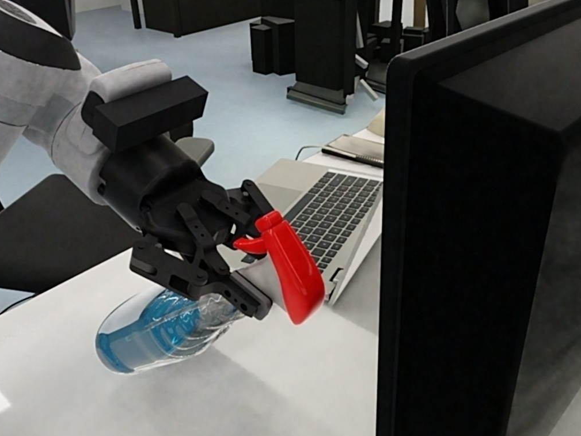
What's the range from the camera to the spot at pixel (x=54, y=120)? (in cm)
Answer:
46.1
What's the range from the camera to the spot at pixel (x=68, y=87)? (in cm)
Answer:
46.0
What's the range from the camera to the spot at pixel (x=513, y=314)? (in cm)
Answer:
29.2
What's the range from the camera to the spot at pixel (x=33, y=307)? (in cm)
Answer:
68.4
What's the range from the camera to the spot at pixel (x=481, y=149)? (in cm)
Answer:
24.8
